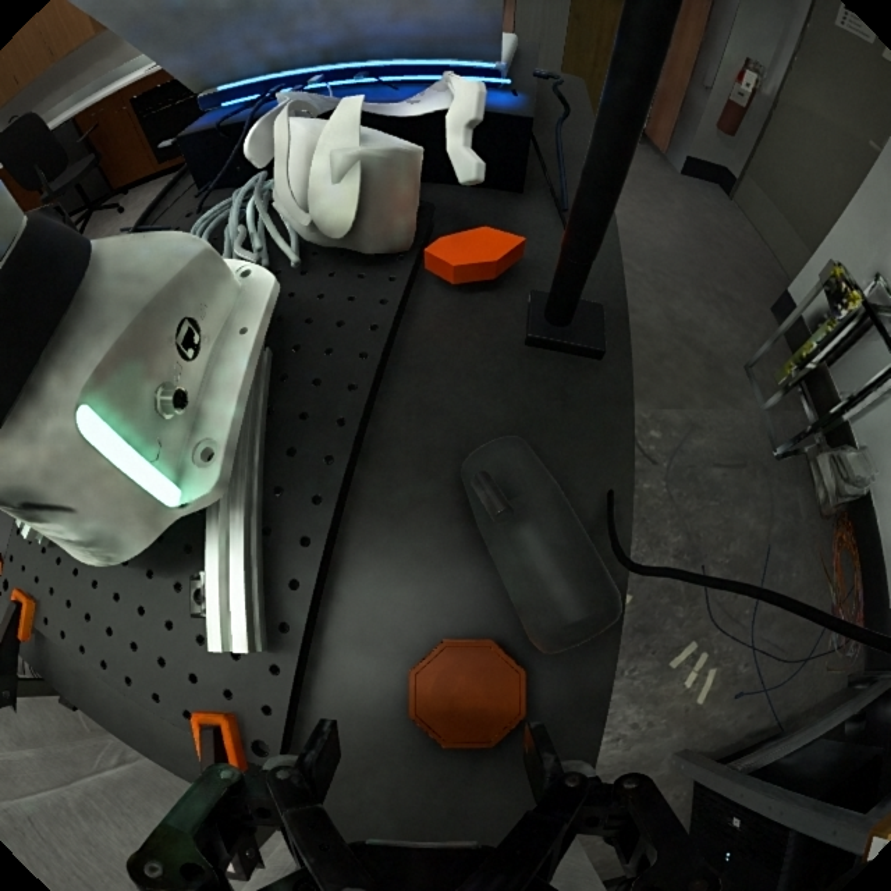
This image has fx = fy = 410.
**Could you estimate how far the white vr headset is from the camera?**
Looking through the camera, the white vr headset is about 22.8 centimetres away.

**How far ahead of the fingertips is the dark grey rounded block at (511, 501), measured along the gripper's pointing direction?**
Looking down the gripper's axis, the fingertips are behind the dark grey rounded block by 4.0 centimetres.

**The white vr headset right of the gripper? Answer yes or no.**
No.

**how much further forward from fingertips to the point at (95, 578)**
In the gripper's forward direction, the gap from the tips to the point at (95, 578) measures 5.2 centimetres.

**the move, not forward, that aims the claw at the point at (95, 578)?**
The sideways and vertical offset from the gripper's axis to the point at (95, 578) is 23.7 centimetres left and 3.5 centimetres up.

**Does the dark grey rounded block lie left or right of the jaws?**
To grasp the dark grey rounded block, the jaws have to slide right.

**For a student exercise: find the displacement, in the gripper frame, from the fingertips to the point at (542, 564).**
For the tool tip to get to the point at (542, 564), move it 5.1 centimetres right, 7.1 centimetres up and 2.9 centimetres forward.

